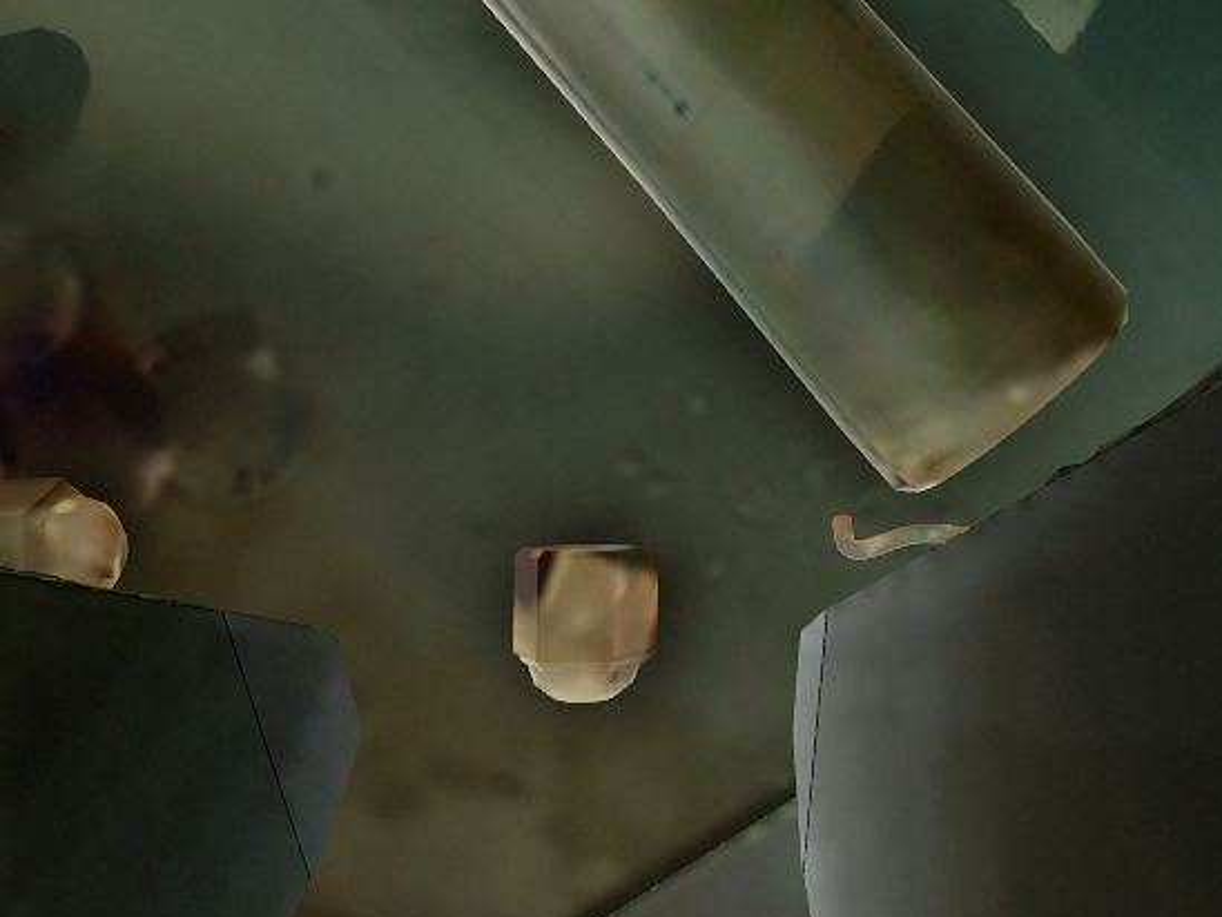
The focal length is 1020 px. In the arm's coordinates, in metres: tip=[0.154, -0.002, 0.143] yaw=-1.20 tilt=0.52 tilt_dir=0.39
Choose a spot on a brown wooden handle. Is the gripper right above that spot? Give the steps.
Brown wooden handle: pixel (962, 335)
Going straight down, the gripper lands at: (624, 566)
Offset right in the image ≈ 0.038 m
Offset up in the image ≈ 0.027 m
Image right, in the arm's axes = (cos(yaw), sin(yaw)) = (cos(-1.20), sin(-1.20)) = (0.362, -0.932)
Image up, in the arm's axes = (-sin(yaw), cos(yaw)) = (0.932, 0.362)
Move = offset right · image right + offset up · image up = 0.038 · (0.362, -0.932) + 0.027 · (0.932, 0.362) = (0.039, -0.026) m
Target = tip + move = (0.154, -0.002) + (0.039, -0.026) = (0.193, -0.028) m
Length of the move = √(0.039² + (-0.026)²) = 0.047 m
Lined up (within 0.02 m)? 0.047 ≥ 0.02, so no
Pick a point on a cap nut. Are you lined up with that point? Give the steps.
Cap nut: pixel (574, 641)
Going straight down, the gripper lands at: (624, 566)
Offset right in the image ≈ -0.007 m
Offset up in the image ≈ -0.009 m
Image right, in the arm's axes = (cos(yaw), sin(yaw)) = (cos(-1.20), sin(-1.20)) = (0.362, -0.932)
Image up, in the arm's axes = (-sin(yaw), cos(yaw)) = (0.932, 0.362)
Move = offset right · image right + offset up · image up = -0.007 · (0.362, -0.932) + (-0.009) · (0.932, 0.362) = (-0.011, 0.003) m
Target = tip + move = (0.154, -0.002) + (-0.011, 0.003) = (0.143, 0.001) m
Length of the move = √((-0.011)² + 0.003²) = 0.011 m
Lined up (within 0.02 m)? 0.011 < 0.02, so yes
